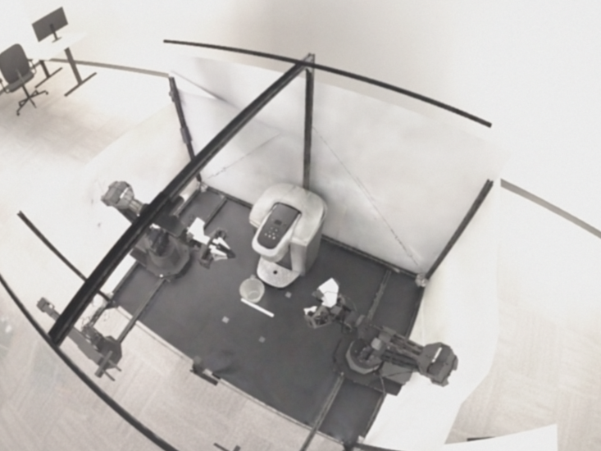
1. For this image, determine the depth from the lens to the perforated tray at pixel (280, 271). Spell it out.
One hundred thirty-three centimetres.
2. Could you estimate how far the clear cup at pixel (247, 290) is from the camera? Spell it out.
One hundred twenty-nine centimetres.
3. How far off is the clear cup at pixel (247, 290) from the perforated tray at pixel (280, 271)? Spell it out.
Sixteen centimetres.
